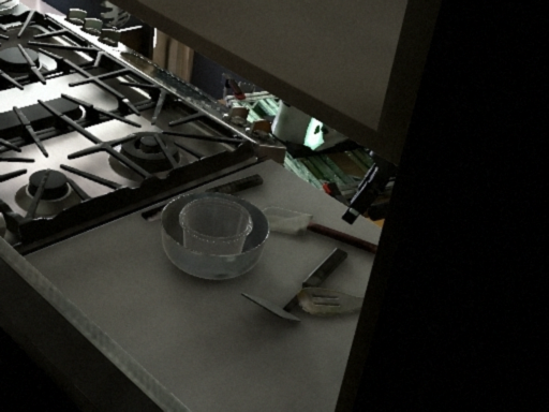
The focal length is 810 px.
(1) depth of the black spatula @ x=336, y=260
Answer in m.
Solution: ~1.36 meters.
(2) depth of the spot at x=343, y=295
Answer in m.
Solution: ~1.29 meters.
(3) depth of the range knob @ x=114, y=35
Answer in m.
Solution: ~1.95 meters.
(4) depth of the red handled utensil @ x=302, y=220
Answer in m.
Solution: ~1.45 meters.
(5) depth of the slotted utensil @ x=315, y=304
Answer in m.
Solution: ~1.26 meters.
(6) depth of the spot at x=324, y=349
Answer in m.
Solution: ~1.20 meters.
